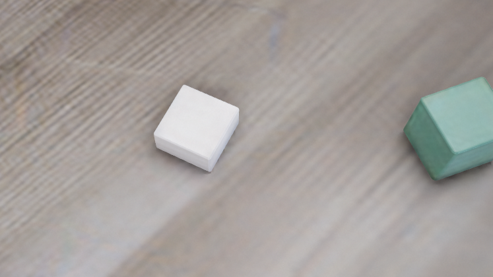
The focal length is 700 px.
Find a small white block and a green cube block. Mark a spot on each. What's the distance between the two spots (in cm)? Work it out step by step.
Small white block: pixel (192, 115), depth ≈ 32.1 cm
Green cube block: pixel (445, 126), depth ≈ 29.3 cm
Gap in the image plane ≈ 10.5 cm
Depth gap = 32.1 - 29.3 = 2.8 cm
Total distance = √(gap in the image plane² + depth gap²) = √(10.5² + 2.8²) = 10.9 cm
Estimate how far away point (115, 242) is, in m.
0.32
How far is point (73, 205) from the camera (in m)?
0.33
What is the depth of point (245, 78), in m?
0.34
